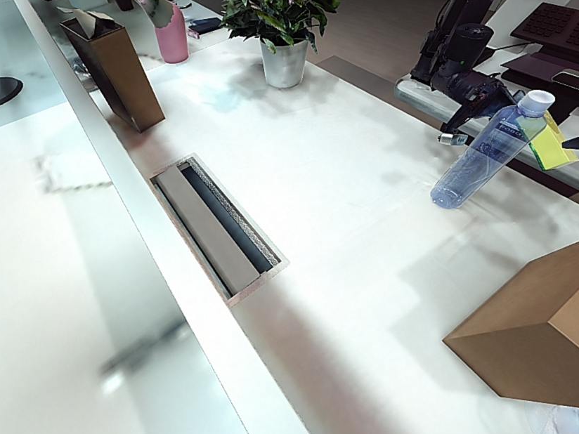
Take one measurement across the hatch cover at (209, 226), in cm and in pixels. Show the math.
Real size: about 6.2 cm
Endpoints: (193, 237), (218, 220)
Apparent size = sqrt((218 - 193)^2 + (237 - 220)^2) = 30 px
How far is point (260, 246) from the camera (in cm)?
49.7
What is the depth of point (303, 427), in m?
0.083
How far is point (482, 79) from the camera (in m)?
0.474
